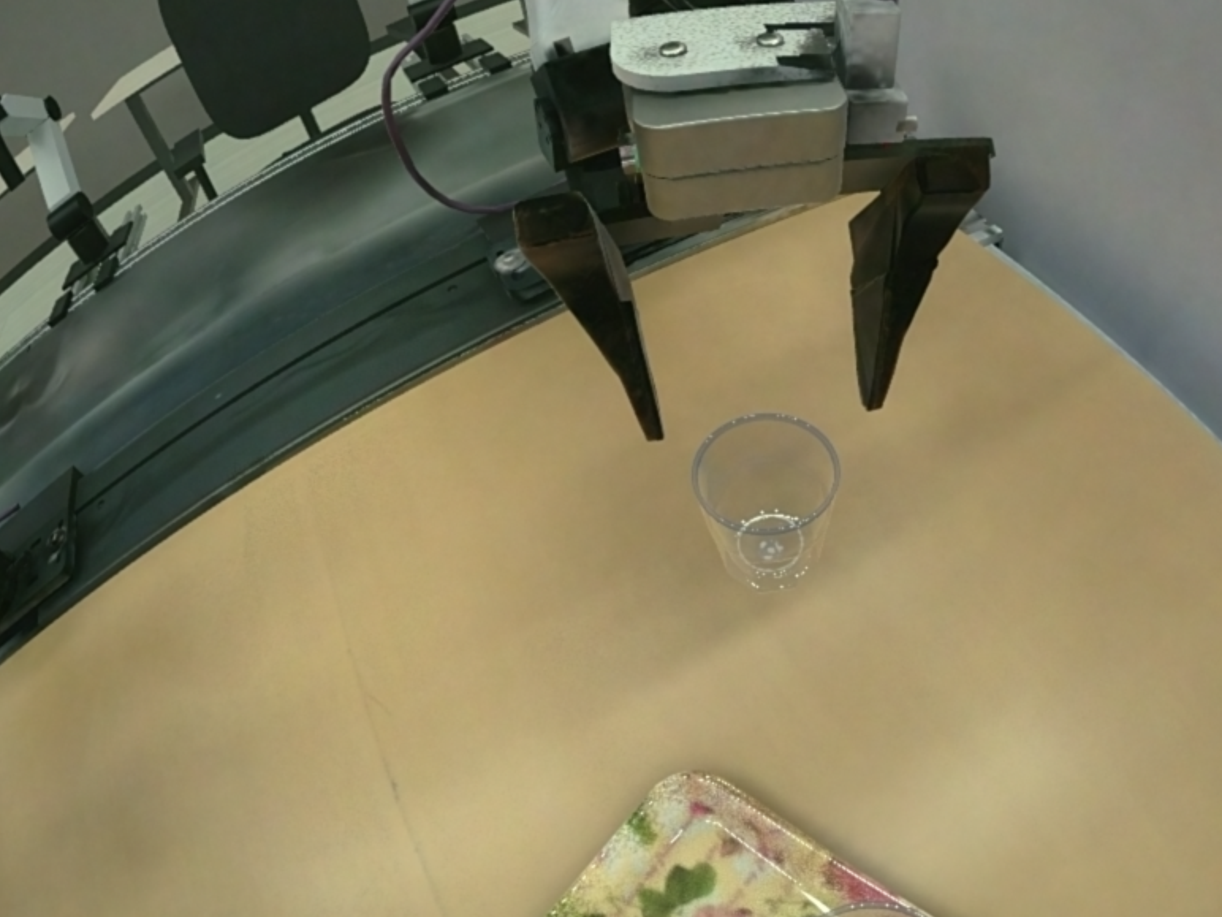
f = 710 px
- What depth does the camera see the small clear glass seen at [784, 504] at?
- 36.1 cm.
- For a two-finger grasp, how wide is the small clear glass seen at [784, 504]?
- 6.0 cm.
